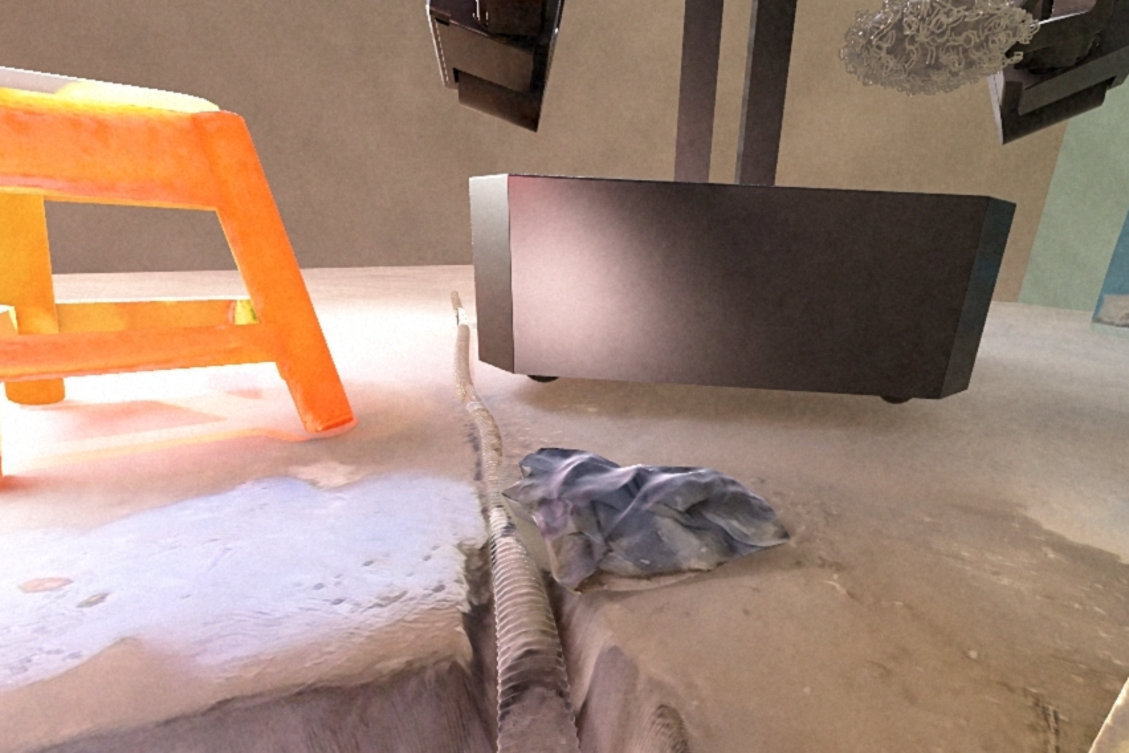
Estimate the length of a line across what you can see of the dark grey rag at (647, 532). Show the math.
Real size: about 18.4 cm
Edge pixels: (512, 513), (775, 550)
Size in the image = sqrt((775 - 512)^2 + (550 - 513)^2) = 266 px
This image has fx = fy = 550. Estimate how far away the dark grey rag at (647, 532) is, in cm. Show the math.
Depth = focal length * real size / size in the image = 550 * 18.4 / 266 = 38.0 cm
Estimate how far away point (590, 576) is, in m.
0.321
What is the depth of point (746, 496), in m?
0.394
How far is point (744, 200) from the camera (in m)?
0.560
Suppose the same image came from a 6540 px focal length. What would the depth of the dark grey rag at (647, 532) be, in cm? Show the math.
Depth = focal length * real size / size in the image = 6540 * 18.4 / 266 = 452.4 cm
